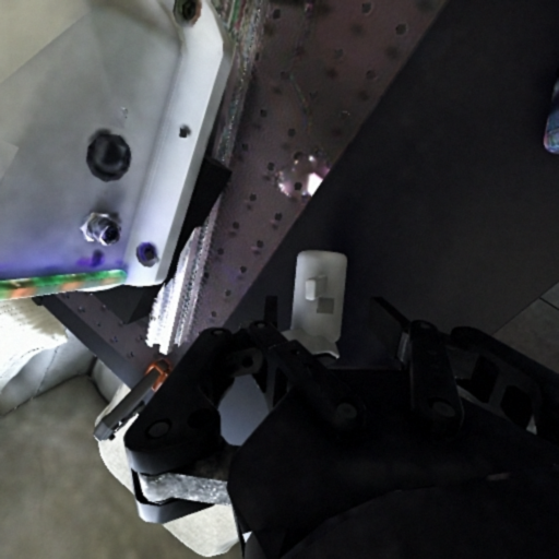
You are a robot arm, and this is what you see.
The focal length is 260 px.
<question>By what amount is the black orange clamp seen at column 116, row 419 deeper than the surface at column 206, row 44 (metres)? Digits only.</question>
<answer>0.123</answer>
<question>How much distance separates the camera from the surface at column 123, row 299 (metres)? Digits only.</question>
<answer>0.196</answer>
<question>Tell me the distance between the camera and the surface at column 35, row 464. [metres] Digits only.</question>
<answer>0.688</answer>
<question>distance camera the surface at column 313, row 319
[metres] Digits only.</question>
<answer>0.163</answer>
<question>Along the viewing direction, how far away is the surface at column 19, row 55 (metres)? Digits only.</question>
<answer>0.087</answer>
